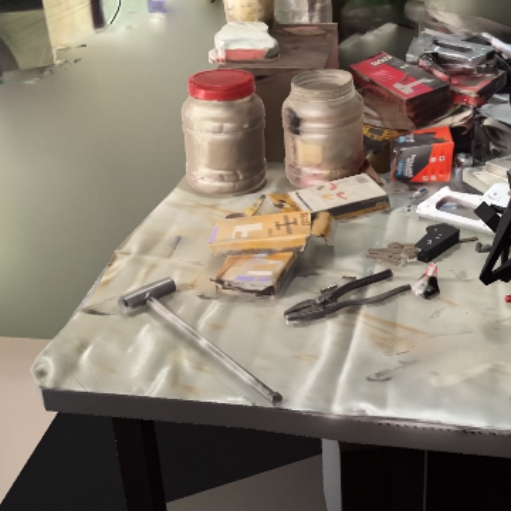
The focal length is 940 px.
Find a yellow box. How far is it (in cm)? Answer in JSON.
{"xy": [297, 233], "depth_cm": 153.2}
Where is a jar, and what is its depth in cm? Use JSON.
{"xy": [212, 139], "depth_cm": 175.2}
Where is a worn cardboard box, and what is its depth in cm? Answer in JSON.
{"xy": [261, 277], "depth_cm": 146.7}
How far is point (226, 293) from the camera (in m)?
1.476
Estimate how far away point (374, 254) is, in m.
1.566
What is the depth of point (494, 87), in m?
1.937
